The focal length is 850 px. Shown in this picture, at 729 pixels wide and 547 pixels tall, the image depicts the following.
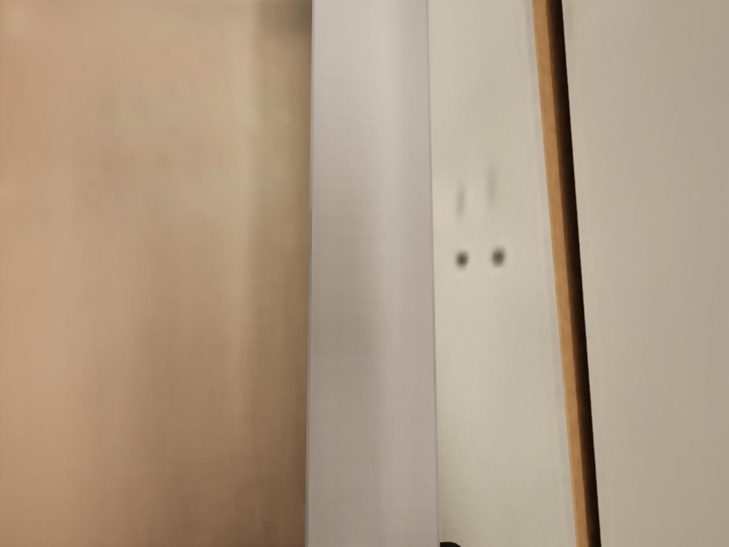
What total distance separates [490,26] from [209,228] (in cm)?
8.7

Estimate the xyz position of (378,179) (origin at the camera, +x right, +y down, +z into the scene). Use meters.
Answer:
(0.002, -0.011, 0.104)

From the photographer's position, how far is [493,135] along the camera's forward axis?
0.20 meters

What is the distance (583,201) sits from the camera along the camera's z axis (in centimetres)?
18.1

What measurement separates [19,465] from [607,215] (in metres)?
0.13

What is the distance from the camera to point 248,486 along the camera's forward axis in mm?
210

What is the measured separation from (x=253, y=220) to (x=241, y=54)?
51 millimetres

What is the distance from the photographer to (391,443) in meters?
0.10

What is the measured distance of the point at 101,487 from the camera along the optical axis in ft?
0.60

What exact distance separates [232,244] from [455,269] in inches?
2.41

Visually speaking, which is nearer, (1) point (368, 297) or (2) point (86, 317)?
(1) point (368, 297)

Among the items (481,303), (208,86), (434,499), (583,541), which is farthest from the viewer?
(208,86)

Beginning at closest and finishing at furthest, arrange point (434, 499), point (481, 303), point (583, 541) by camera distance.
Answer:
point (434, 499) → point (583, 541) → point (481, 303)

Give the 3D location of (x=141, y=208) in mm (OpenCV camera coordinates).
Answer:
(-55, -16, 210)

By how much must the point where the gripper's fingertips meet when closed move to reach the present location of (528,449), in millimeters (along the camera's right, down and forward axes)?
(34, -3, 73)

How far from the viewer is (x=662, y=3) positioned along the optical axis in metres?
0.17

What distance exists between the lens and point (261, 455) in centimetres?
21.5

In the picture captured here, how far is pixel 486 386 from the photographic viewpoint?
0.19m

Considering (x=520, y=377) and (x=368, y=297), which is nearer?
(x=368, y=297)

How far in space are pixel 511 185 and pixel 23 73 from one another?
116mm

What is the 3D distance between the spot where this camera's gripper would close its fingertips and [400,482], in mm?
23

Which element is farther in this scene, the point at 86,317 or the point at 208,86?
the point at 208,86

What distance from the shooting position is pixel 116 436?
0.622 ft

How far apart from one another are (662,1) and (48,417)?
15.4 cm

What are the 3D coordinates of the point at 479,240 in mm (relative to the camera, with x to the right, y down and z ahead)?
(27, -8, 201)

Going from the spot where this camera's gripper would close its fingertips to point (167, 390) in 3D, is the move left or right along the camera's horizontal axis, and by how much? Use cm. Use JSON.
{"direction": "left", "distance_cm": 4.8}
